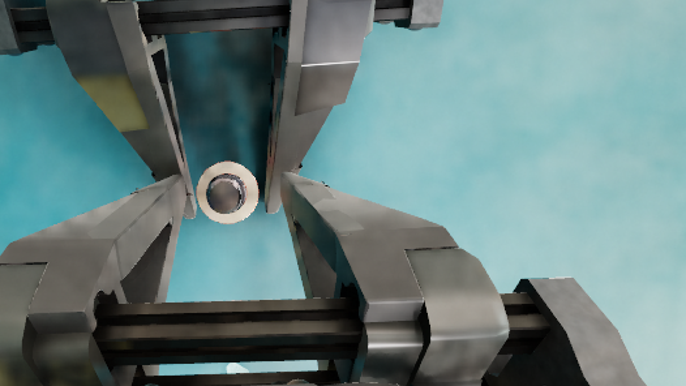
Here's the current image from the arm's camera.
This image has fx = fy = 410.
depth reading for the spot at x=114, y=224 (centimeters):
9.1
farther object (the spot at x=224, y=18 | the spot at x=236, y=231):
spot at x=236, y=231
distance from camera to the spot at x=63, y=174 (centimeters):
17.3
